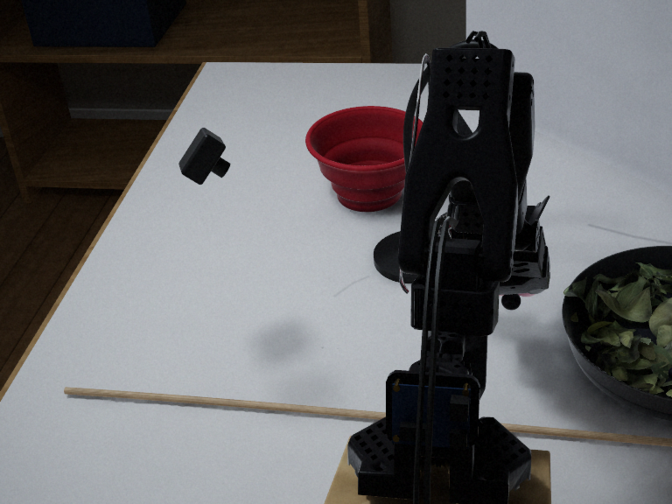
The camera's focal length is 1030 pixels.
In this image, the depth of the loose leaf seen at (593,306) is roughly 96.3 cm.
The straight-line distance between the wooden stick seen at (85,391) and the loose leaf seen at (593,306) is 47.6 cm.
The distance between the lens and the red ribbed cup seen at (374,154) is 118.3 cm.
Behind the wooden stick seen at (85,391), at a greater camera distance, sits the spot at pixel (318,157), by 16.3 cm.
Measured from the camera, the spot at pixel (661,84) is 107.6 cm away.
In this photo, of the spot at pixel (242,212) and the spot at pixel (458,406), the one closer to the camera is the spot at pixel (458,406).
